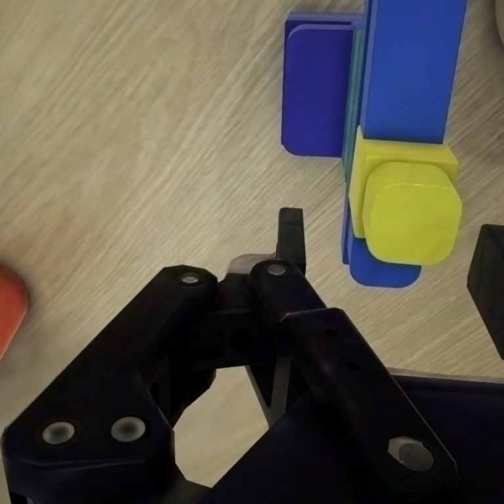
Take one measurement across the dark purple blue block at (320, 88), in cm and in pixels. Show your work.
True size: about 6.7 cm
Edges: (318, 156), (324, 17)
Size in the image = sqrt((324 - 318)^2 + (156 - 17)^2) = 139 px
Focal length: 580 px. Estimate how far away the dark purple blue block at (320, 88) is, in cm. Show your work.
Distance = focal length * true size / size in the image = 580 * 6.7 / 139 = 28.0 cm
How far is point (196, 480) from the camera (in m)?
0.517
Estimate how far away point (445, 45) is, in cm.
19.3
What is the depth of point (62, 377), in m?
0.093
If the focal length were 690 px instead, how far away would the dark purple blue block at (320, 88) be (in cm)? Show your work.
Distance = focal length * true size / size in the image = 690 * 6.7 / 139 = 33.3 cm
